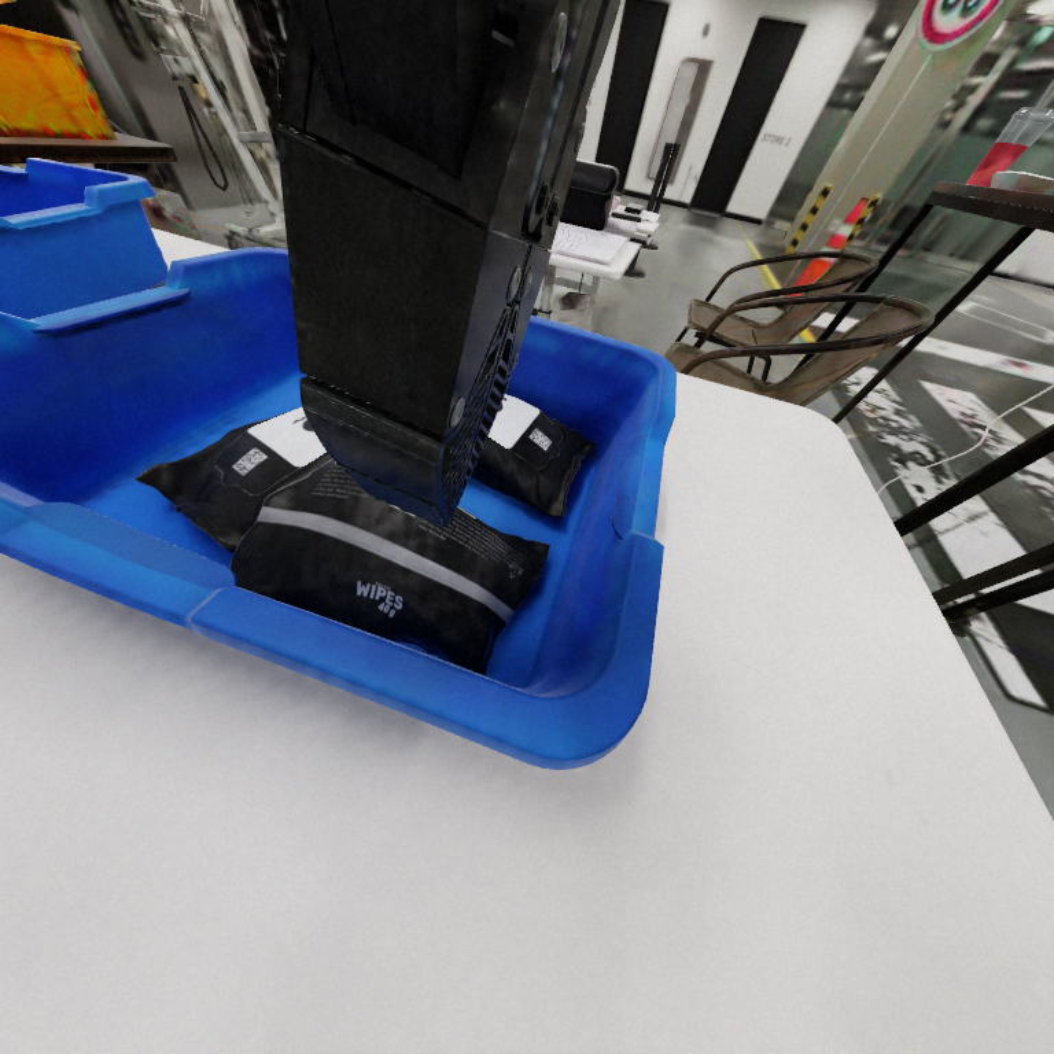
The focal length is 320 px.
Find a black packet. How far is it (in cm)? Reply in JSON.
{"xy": [238, 486], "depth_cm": 16.5}
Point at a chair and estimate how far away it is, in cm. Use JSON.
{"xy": [697, 312], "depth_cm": 156.6}
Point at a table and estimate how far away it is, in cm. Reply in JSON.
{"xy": [1020, 210], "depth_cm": 76.0}
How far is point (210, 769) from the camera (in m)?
0.121
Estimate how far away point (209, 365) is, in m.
0.219
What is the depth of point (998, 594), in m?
1.010
